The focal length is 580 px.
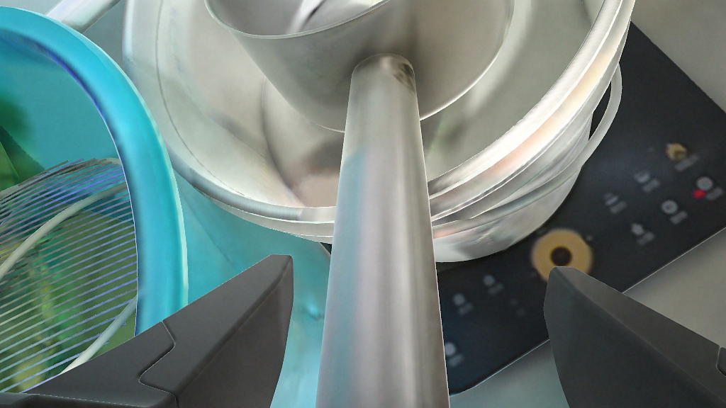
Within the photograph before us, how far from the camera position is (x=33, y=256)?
399 millimetres

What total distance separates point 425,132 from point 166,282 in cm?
19.2

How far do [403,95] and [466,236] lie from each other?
0.414 feet

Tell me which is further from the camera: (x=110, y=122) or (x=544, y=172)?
(x=544, y=172)

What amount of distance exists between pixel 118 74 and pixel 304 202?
5.84 inches

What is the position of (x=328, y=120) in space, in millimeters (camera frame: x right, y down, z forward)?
(-19, -46, 315)

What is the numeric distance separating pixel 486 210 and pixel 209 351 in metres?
0.197

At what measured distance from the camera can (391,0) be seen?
240 millimetres

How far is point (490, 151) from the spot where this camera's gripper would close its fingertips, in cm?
11.0

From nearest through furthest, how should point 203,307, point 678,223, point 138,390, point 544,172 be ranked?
point 138,390 < point 203,307 < point 544,172 < point 678,223

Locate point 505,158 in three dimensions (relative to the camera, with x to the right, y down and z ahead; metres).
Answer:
(0.055, -0.018, 0.223)

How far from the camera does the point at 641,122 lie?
16.11 inches

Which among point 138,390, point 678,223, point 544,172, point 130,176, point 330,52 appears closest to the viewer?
point 138,390

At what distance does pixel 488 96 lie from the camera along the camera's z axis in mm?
342

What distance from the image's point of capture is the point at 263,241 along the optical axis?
0.344 meters

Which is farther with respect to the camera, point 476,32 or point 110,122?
point 476,32

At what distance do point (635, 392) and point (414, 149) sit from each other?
13.5 cm

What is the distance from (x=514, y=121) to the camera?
1.092ft

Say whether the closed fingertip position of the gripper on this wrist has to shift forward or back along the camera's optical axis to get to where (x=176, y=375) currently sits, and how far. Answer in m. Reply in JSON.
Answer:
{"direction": "back", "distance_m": 0.048}

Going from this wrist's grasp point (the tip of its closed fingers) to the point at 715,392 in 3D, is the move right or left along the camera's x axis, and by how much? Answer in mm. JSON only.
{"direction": "right", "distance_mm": 29}

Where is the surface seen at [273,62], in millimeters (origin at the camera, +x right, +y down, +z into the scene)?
(-44, -69, 282)

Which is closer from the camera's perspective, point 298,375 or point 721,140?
point 298,375

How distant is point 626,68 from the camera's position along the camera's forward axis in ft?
1.386

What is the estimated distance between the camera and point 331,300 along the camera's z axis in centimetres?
15.0

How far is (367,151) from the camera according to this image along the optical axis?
19.6 cm

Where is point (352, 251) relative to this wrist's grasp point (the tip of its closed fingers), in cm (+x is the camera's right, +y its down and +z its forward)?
(-1.4, -0.3, 4.6)

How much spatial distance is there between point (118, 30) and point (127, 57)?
194 mm
